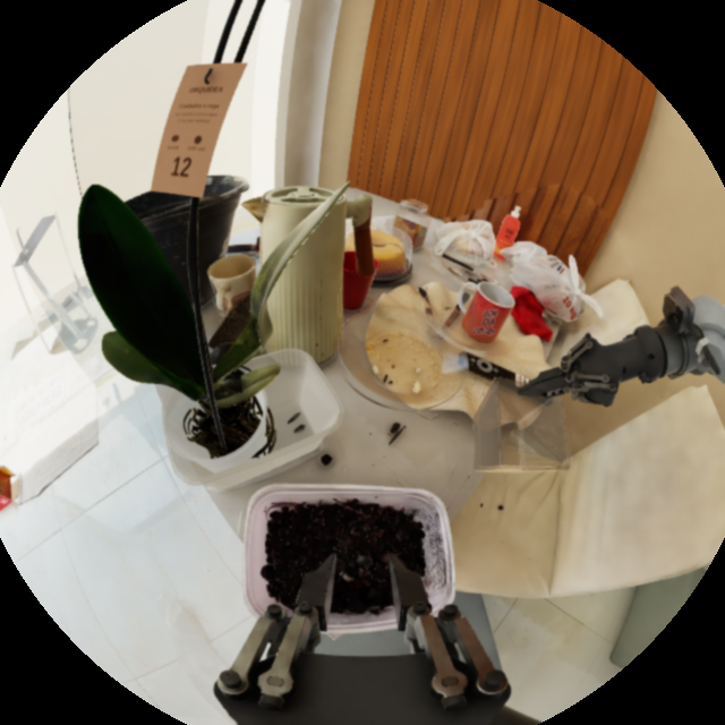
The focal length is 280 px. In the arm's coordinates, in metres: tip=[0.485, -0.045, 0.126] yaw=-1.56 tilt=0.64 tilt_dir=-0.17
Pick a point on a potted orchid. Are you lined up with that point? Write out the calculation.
Potted orchid: pixel (128, 259)
Spot straight below the gripper: (347, 559)
Error right in the image ≈ -0.232 m
Error up in the image ≈ 0.187 m
Image right, in the arm's axes = (cos(yaw), sin(yaw)) = (cos(-1.56), sin(-1.56)) = (0.011, -1.000)
Image up, in the arm's axes = (-sin(yaw), cos(yaw)) = (1.000, 0.011)
Move = error right × image right + error up × image up = -0.232 × (0.011, -1.000) + 0.187 × (1.000, 0.011) = (0.184, 0.234) m
New position = tip + move = (0.485, -0.045) + (0.184, 0.234) = (0.669, 0.189) m
Length of the move = √(0.184² + 0.234²) = 0.298 m
Lined up (within 0.02 m)? 0.298 ≥ 0.02, so no
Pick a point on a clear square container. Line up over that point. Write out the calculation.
Clear square container: pixel (526, 433)
Spot straight below the gripper: (347, 559)
Error right in the image ≈ 0.237 m
Error up in the image ≈ 0.138 m
Image right, in the arm's axes = (cos(yaw), sin(yaw)) = (cos(-1.56), sin(-1.56)) = (0.011, -1.000)
Image up, in the arm's axes = (-sin(yaw), cos(yaw)) = (1.000, 0.011)
Move = error right × image right + error up × image up = 0.237 × (0.011, -1.000) + 0.138 × (1.000, 0.011) = (0.141, -0.235) m
New position = tip + move = (0.485, -0.045) + (0.141, -0.235) = (0.626, -0.280) m
Length of the move = √(0.141² + (-0.235)²) = 0.274 m
Lined up before the move (within 0.02 m)? 0.274 ≥ 0.02, so no
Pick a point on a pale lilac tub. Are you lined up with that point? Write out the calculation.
Pale lilac tub: pixel (440, 546)
Spot straight below the gripper: (347, 559)
Error right in the image ≈ 0.094 m
Error up in the image ≈ 0.009 m
Image right, in the arm's axes = (cos(yaw), sin(yaw)) = (cos(-1.56), sin(-1.56)) = (0.011, -1.000)
Image up, in the arm's axes = (-sin(yaw), cos(yaw)) = (1.000, 0.011)
Move = error right × image right + error up × image up = 0.094 × (0.011, -1.000) + 0.009 × (1.000, 0.011) = (0.010, -0.094) m
New position = tip + move = (0.485, -0.045) + (0.010, -0.094) = (0.495, -0.139) m
Length of the move = √(0.010² + (-0.094)²) = 0.095 m
Lined up (within 0.02 m)? 0.095 ≥ 0.02, so no
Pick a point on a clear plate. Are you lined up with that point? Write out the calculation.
Clear plate: pixel (446, 365)
Spot straight below the gripper: (347, 559)
Error right in the image ≈ 0.167 m
Error up in the image ≈ 0.302 m
Image right, in the arm's axes = (cos(yaw), sin(yaw)) = (cos(-1.56), sin(-1.56)) = (0.011, -1.000)
Image up, in the arm's axes = (-sin(yaw), cos(yaw)) = (1.000, 0.011)
Move = error right × image right + error up × image up = 0.167 × (0.011, -1.000) + 0.302 × (1.000, 0.011) = (0.304, -0.164) m
New position = tip + move = (0.485, -0.045) + (0.304, -0.164) = (0.789, -0.209) m
Length of the move = √(0.304² + (-0.164)²) = 0.345 m
Lined up (within 0.02 m)? 0.345 ≥ 0.02, so no
